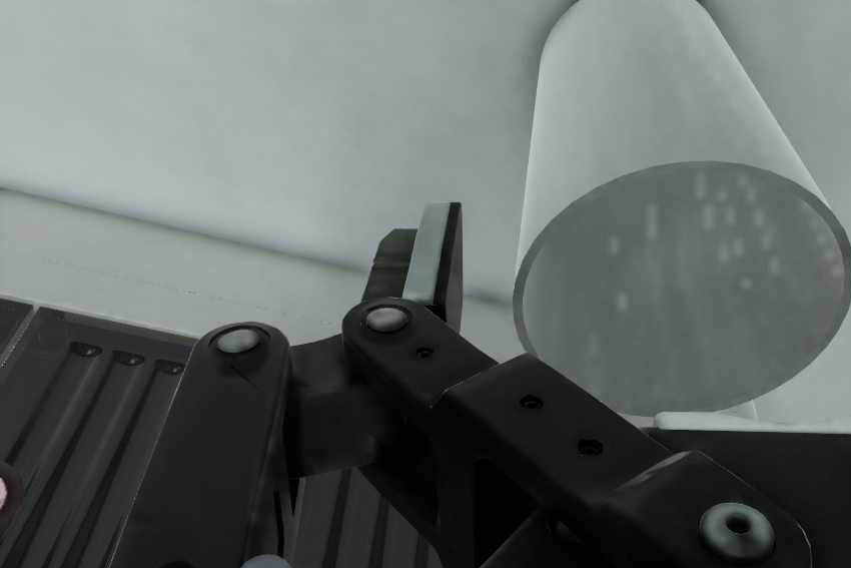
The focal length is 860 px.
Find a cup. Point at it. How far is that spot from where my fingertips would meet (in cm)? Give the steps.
Where the fingertips would meet: pixel (676, 226), depth ≈ 17.2 cm
Cup: pixel (696, 282), depth ≈ 21.3 cm
Forward = object depth - fingertip depth = 21.3 - 17.2 = 4.1 cm
Right of the fingertips ≈ 1.3 cm
Down from the fingertips ≈ 1.1 cm
Total distance = √(forward² + right² + down²) = √(4.1² + 1.3² + 1.1²) = 4.4 cm
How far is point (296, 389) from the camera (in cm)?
11.1
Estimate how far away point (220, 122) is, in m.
0.257
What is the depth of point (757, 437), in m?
0.098
